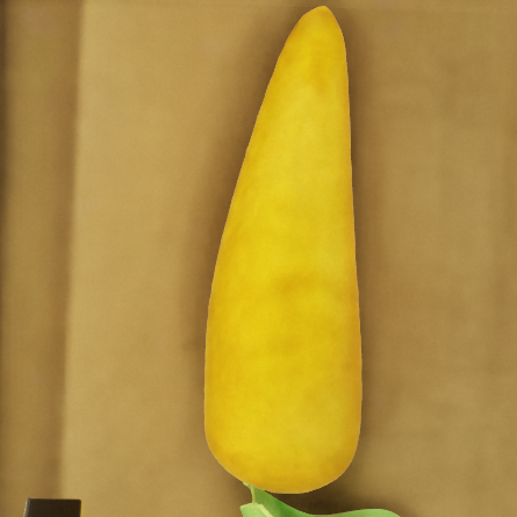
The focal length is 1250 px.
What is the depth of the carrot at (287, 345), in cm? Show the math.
Physical size ≈ 3.5 cm
Opposite edges: (205, 357), (361, 335)
Size in pixels = √((361 − 205)² + (357 − 335)²) = 158 px
Depth = focal length × physical size / size in pixels = 1250 × 3.5 / 158 = 27.7 cm
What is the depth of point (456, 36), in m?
0.297
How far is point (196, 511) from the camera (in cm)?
31.9
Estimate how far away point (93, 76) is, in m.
0.289
